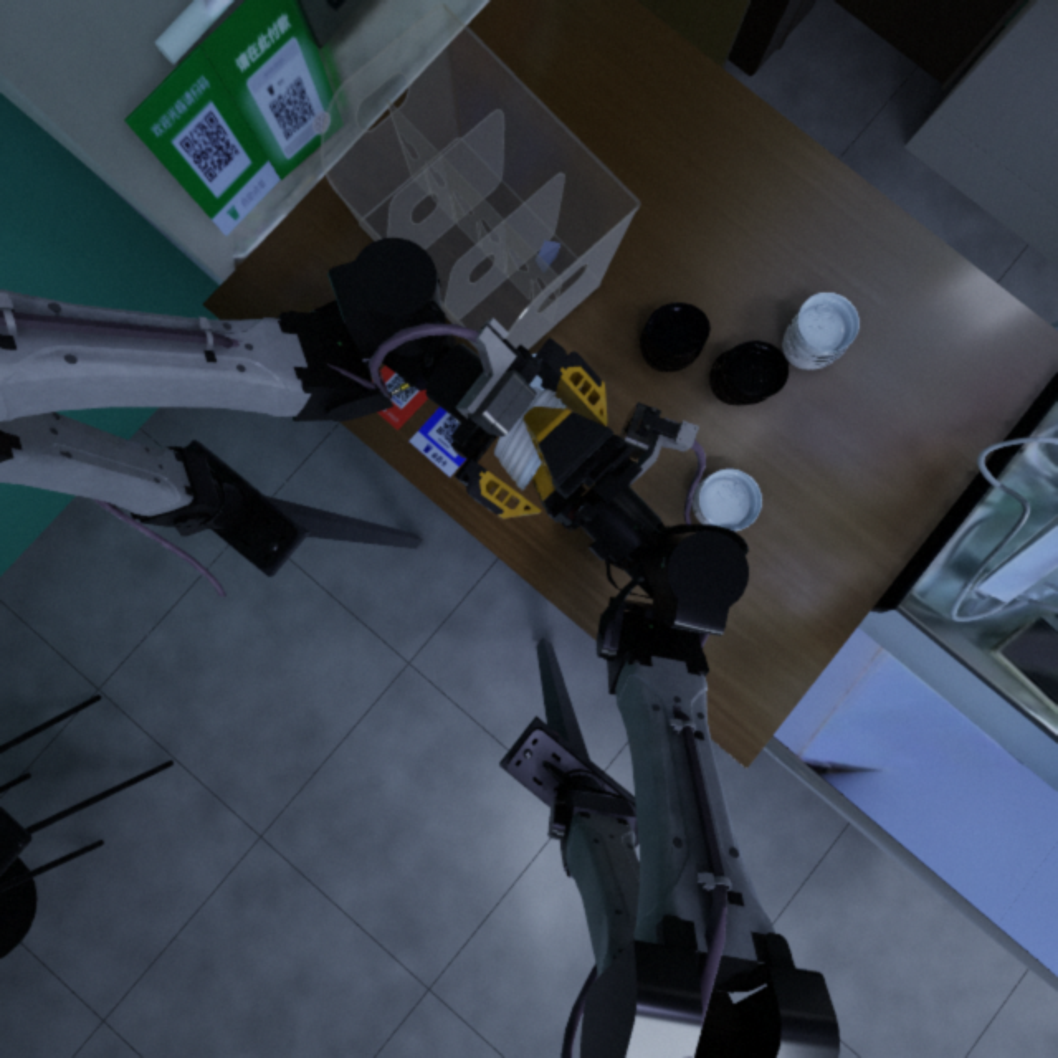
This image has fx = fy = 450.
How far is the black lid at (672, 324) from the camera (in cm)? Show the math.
Real size ≈ 7.8 cm
Edge pixels: (657, 309), (697, 348)
Size in pixels = sqrt((697 - 657)^2 + (348 - 309)^2) = 56 px
Depth = focal length * real size / size in pixels = 450 * 7.8 / 56 = 62.7 cm
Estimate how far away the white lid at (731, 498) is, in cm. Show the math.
Real size ≈ 8.1 cm
Edge pixels: (699, 489), (760, 507)
Size in pixels = sqrt((760 - 699)^2 + (507 - 489)^2) = 64 px
Depth = focal length * real size / size in pixels = 450 * 8.1 / 64 = 57.0 cm
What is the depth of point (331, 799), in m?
1.629
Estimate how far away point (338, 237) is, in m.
0.670
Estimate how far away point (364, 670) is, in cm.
166.2
